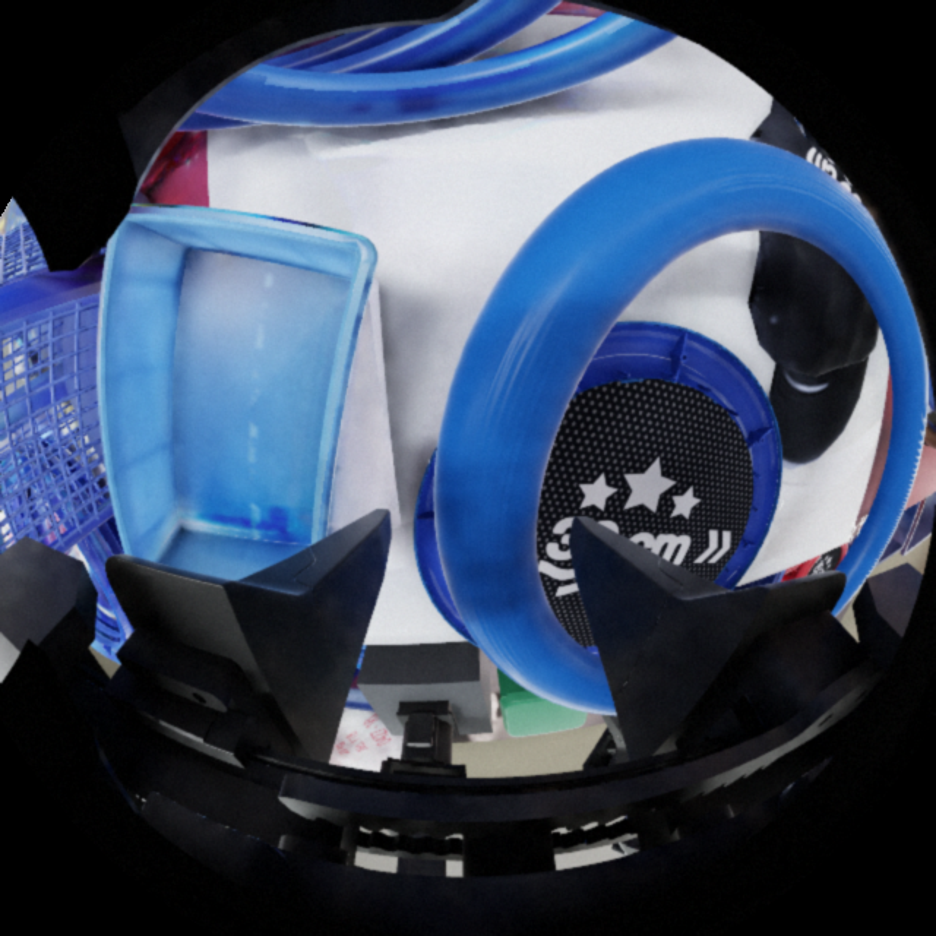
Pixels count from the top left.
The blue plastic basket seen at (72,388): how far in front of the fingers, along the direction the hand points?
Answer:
10.7 centimetres
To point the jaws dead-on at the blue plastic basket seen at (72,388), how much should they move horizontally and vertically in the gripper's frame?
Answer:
left by 36.7 centimetres / up by 5.8 centimetres
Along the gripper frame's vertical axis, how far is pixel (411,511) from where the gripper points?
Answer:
down by 6.2 centimetres
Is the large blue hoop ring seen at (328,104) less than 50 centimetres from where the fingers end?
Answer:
yes
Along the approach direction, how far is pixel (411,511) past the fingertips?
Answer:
12.8 centimetres
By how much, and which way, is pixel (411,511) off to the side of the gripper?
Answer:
left by 4.3 centimetres
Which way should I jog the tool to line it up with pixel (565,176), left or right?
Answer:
right
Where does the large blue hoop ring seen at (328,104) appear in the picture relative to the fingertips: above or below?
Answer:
above
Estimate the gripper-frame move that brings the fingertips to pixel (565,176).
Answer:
right by 5.5 centimetres / up by 16.1 centimetres / forward by 11.9 centimetres
